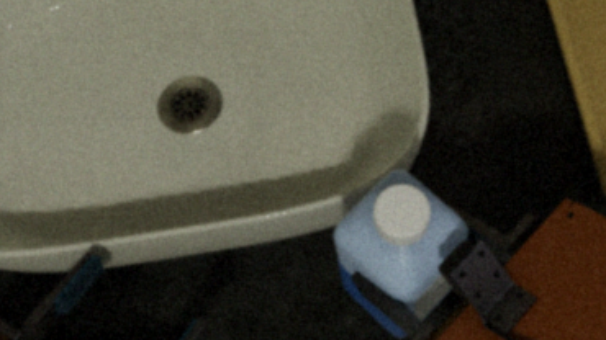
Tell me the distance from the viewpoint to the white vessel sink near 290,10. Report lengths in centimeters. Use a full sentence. From where the picture was taken, the white vessel sink near 290,10 is about 82.9cm away.
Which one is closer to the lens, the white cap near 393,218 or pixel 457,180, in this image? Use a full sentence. Of the white cap near 393,218 and pixel 457,180, the lower depth value goes to the white cap near 393,218.
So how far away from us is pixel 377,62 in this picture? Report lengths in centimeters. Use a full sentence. Seen from the camera, pixel 377,62 lies at a depth of 76.7cm.
